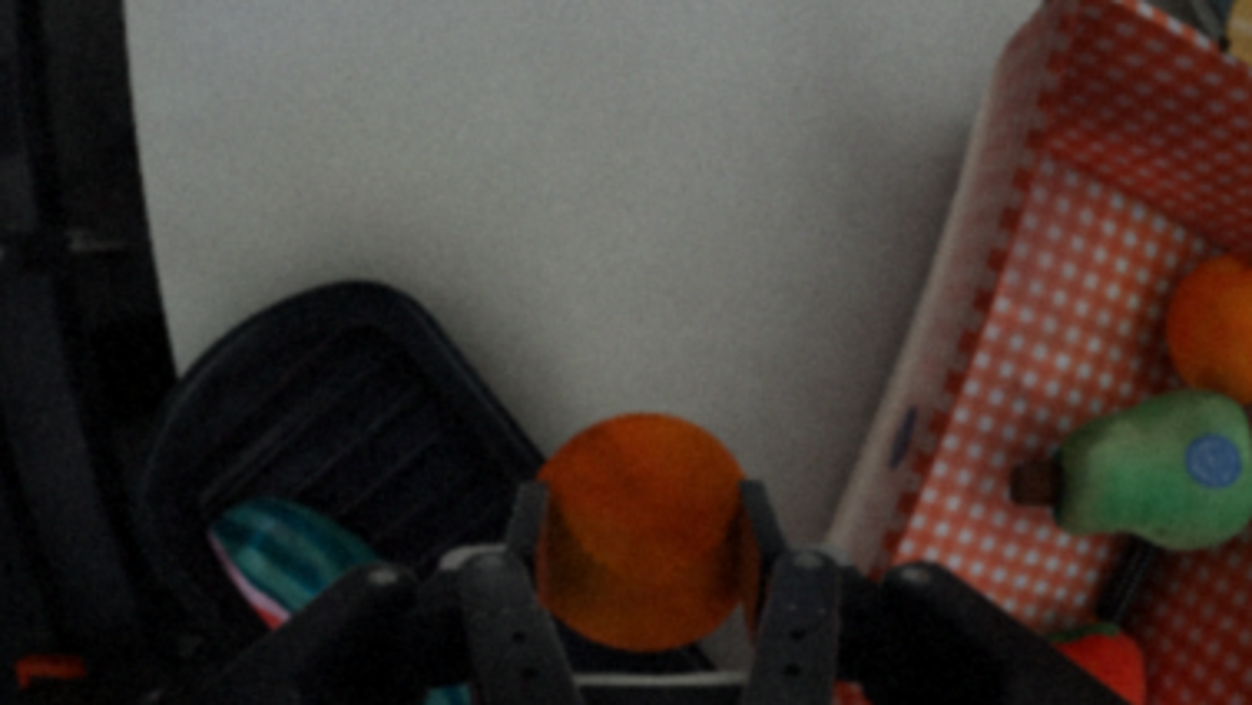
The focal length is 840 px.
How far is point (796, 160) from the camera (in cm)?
27.7
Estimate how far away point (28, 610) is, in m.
0.296
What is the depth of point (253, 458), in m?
0.308
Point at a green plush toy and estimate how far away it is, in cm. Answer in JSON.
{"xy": [1137, 455], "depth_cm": 23.9}
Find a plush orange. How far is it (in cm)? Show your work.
Location: (617, 544)
Edges: (640, 413), (640, 651)
Size in the image = 651 − 413 = 238 px
Actual size ≈ 5.3 cm
Depth = focal length × actual size ÷ size in the image = 840 × 5.3 ÷ 238 = 18.7 cm
